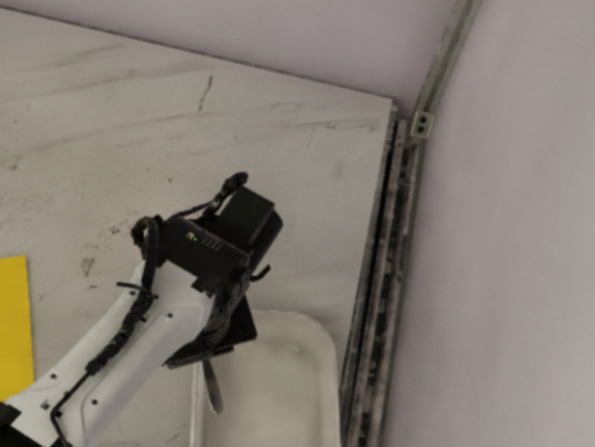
<question>Depth reading at the surface at column 33, row 111?</question>
<answer>about 46.8 inches</answer>
<question>Camera-to-surface at column 272, row 0 range?</question>
<answer>about 47.1 inches</answer>
<question>how far the surface at column 391, row 24 from the surface at column 293, row 113</question>
<answer>about 7.7 inches</answer>
<question>Depth estimate for the surface at column 170, row 137, please.</question>
<answer>about 47.1 inches</answer>
